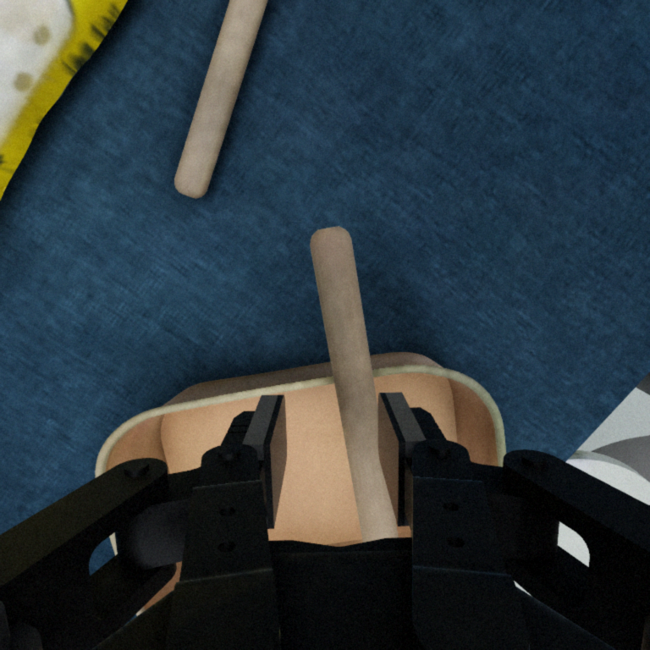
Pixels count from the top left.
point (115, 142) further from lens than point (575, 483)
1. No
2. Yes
2
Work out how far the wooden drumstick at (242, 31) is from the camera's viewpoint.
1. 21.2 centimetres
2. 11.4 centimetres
1
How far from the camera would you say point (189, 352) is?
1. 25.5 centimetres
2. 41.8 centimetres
1
